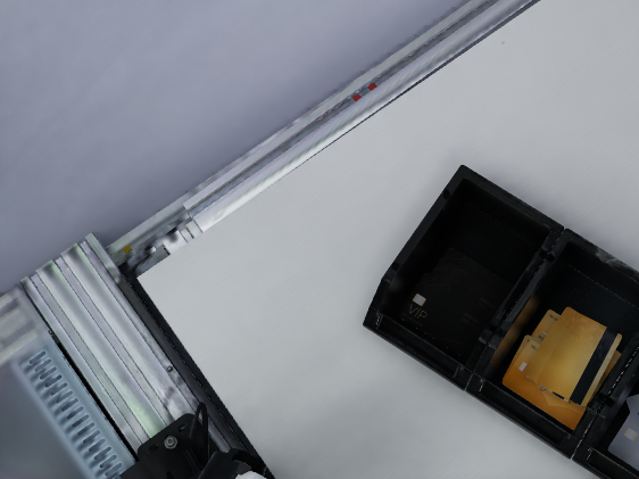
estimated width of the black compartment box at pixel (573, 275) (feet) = 0.4
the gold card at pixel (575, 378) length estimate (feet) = 0.3
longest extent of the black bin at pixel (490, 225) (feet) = 0.6
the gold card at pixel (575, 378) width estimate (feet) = 0.2
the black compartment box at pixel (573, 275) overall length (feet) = 0.6
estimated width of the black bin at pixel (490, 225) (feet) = 0.4
